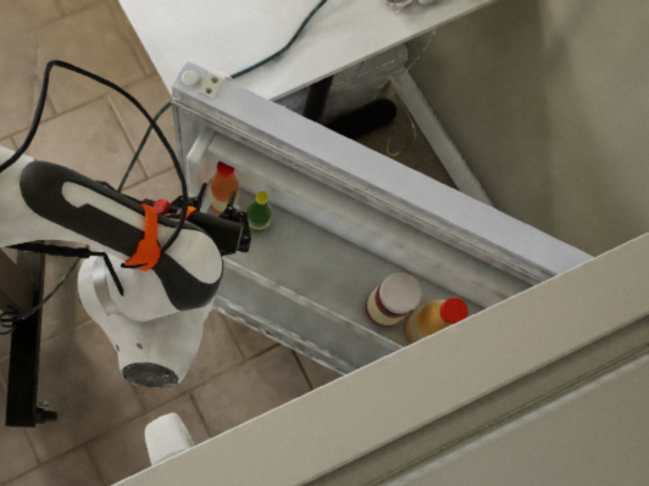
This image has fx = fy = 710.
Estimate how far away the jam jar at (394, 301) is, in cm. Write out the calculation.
Physical span ≈ 6.5 cm
Endpoints: (378, 285), (407, 314)
Span in pixels = √((407 - 378)² + (314 - 285)²) = 41 px
Depth = focal length × physical span / span in pixels = 710 × 6.5 / 41 = 112.6 cm
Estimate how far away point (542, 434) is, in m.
0.458
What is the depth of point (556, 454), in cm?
45.5
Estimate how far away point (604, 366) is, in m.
0.490
